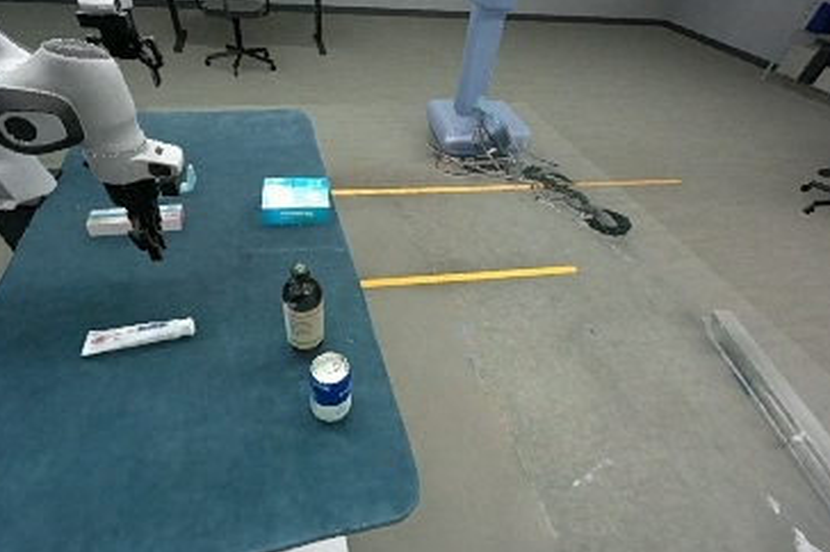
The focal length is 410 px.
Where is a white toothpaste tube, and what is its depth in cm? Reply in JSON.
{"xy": [99, 345], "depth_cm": 72.7}
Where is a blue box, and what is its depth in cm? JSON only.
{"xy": [288, 199], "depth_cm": 102.4}
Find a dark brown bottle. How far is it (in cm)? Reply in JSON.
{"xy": [302, 318], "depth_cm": 68.1}
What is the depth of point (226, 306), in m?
0.831
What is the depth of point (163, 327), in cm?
74.3
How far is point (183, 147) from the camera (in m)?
1.255
